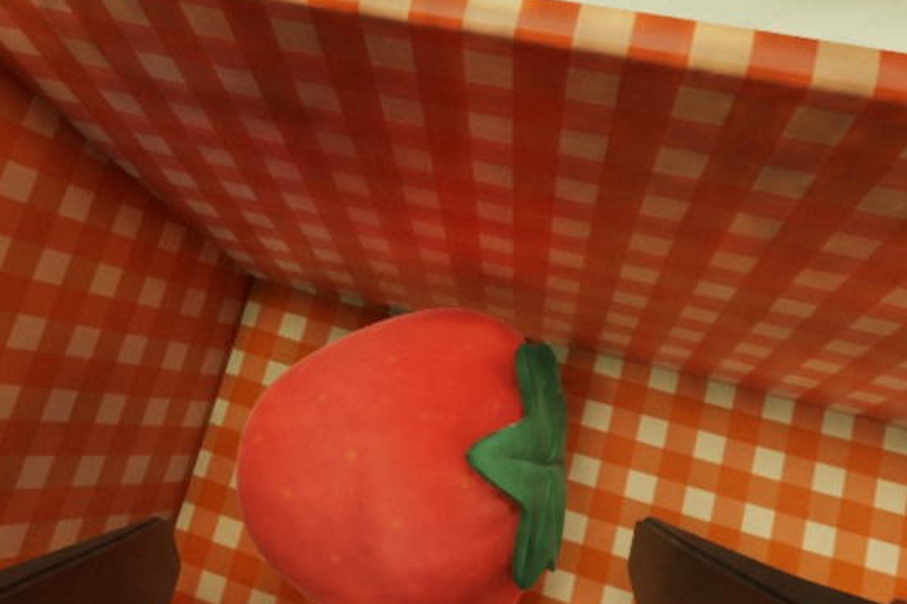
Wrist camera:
What's the left-right and up-down distance between where the gripper is pointing and point (456,254)?
[1] right: 8mm, down: 35mm
[2] right: 8mm, up: 35mm
Answer:
2
Need to align with point (69,469): what's my horizontal and vertical correction?
[1] right: 56mm, up: 1mm
[2] left: 56mm, up: 1mm
Answer:
2
How far are the tips of the gripper jaws from point (280,369)?
[1] 52mm
[2] 87mm
Answer:
1
Forward distance along the approach axis, fingertips to point (456,254)?
[1] 4mm
[2] 7mm
[3] 14mm
[4] 27mm
Answer:
4
How far forward must the end effector still travel before its fingertips draw even with point (69,469), in mm?
Answer:
13mm.
